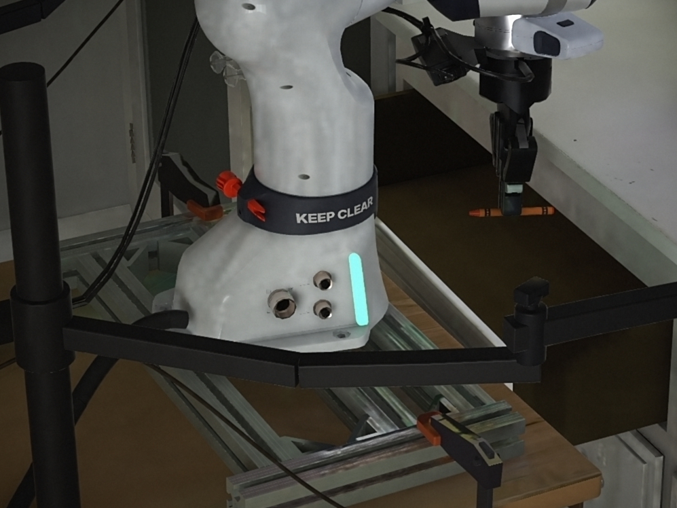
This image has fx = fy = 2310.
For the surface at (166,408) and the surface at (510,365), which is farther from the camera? Comparing the surface at (510,365) and the surface at (166,408), the more distant object is the surface at (166,408).
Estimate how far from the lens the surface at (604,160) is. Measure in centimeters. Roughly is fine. The surface at (604,160) sits 245 cm from the camera.
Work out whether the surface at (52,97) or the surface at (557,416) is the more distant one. Measured from the camera, the farther of the surface at (52,97) and the surface at (557,416) is the surface at (52,97).
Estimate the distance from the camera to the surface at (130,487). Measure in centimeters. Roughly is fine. The surface at (130,487) lies at roughly 201 cm from the camera.
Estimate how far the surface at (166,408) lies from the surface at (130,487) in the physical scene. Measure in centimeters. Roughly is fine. The vector from the surface at (130,487) to the surface at (166,408) has a length of 13 cm.
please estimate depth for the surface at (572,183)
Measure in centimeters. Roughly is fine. Looking through the camera, the surface at (572,183) is about 251 cm away.
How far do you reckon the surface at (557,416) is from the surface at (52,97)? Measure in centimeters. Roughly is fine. The surface at (557,416) and the surface at (52,97) are 180 cm apart.
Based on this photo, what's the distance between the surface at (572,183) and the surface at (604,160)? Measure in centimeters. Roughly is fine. The straight-line distance between the surface at (572,183) and the surface at (604,160) is 7 cm.
